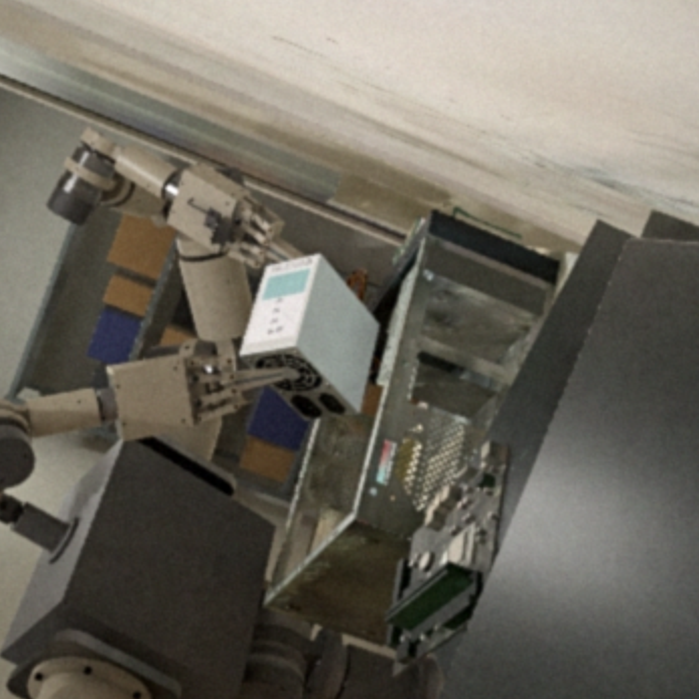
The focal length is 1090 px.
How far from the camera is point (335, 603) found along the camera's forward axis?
1.354 metres

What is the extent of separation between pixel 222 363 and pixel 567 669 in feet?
2.620

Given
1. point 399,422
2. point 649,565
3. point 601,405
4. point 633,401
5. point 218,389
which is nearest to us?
point 649,565

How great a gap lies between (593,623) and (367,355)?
91.1 centimetres

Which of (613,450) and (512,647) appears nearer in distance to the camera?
(613,450)

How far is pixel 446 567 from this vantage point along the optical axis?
905mm

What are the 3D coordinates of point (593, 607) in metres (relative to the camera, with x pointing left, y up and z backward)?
(-0.112, -0.119, -0.497)

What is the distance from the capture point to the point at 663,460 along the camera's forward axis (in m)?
0.482

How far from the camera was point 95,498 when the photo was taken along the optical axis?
4.761 feet

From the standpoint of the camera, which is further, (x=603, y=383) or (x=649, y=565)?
(x=603, y=383)

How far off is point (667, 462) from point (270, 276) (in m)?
0.919

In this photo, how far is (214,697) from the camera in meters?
1.406

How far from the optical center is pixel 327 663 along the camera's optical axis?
5.035 ft

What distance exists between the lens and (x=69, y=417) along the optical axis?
1.187m

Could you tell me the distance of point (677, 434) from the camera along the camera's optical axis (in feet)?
1.567

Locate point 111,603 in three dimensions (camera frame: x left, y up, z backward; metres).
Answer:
(0.295, -0.316, -1.348)

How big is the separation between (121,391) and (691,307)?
31.99 inches
